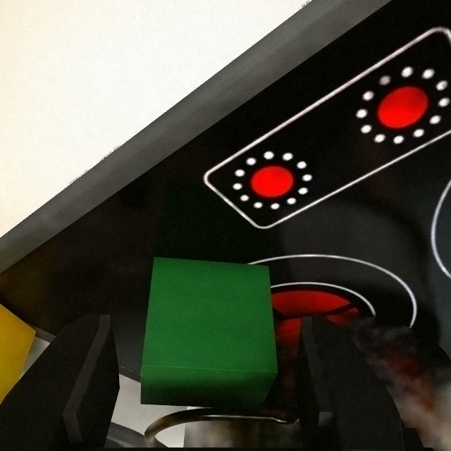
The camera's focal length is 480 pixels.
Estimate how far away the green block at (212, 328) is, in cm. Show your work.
Physical span ≈ 4.5 cm
Edges: (207, 407), (217, 261)
Span in pixels = √((217 − 207)² + (407 − 261)²) = 146 px
Distance = focal length × physical span / span in pixels = 480 × 4.5 / 146 = 14.8 cm
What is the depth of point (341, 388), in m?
0.10
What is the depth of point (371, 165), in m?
0.13
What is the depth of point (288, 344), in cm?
16.5
